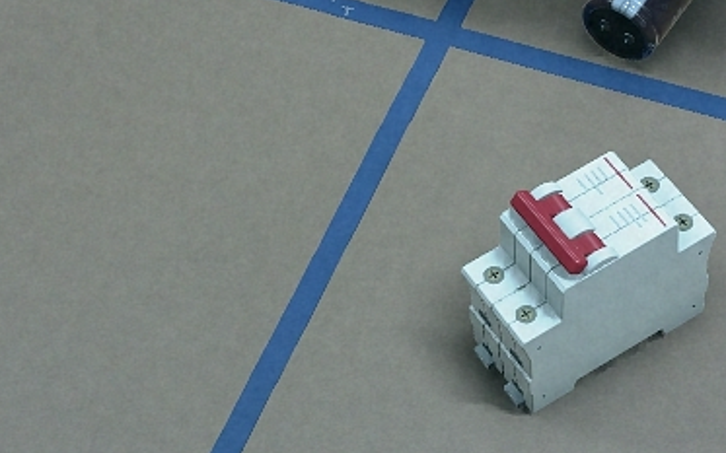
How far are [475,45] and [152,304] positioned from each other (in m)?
0.162

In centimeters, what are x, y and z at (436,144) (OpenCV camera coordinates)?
(2.7, -3.0, 78.3)

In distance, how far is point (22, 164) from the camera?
0.795 meters

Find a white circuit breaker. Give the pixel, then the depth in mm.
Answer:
(559, 240), 664 mm

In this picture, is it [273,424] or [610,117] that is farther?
[610,117]

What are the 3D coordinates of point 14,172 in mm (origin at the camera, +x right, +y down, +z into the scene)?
(-131, -21, 793)

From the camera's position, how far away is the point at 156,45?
2.696ft

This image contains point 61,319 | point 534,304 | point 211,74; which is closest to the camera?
point 534,304

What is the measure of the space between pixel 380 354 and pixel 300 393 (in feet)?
0.102

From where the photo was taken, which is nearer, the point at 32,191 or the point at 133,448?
the point at 133,448

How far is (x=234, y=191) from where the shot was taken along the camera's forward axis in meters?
0.779

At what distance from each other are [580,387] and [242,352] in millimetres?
118

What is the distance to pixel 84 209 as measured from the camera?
0.780m

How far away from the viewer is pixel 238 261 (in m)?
0.761

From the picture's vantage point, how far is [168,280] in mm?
759

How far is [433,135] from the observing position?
785 mm

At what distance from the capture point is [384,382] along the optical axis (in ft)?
2.386

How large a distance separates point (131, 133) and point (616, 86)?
18.3cm
